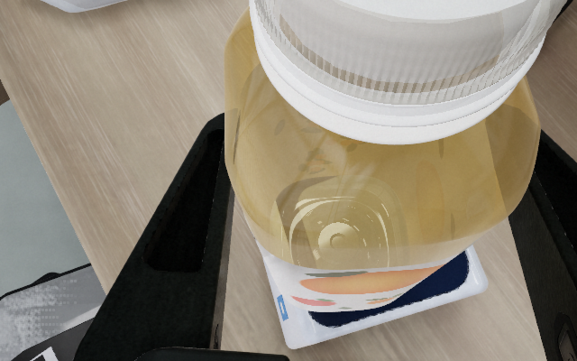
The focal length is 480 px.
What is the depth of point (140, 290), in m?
0.08
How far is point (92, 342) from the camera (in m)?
0.07
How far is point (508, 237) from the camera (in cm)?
30.0
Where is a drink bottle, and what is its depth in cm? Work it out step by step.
Location: (291, 167)
Edges: (224, 149), (529, 183)
Size in the image = √((529 − 224)² + (183 − 149)²) = 307 px
True size ≈ 5.3 cm
Depth = focal length × true size ÷ size in the image = 480 × 5.3 ÷ 307 = 8.3 cm
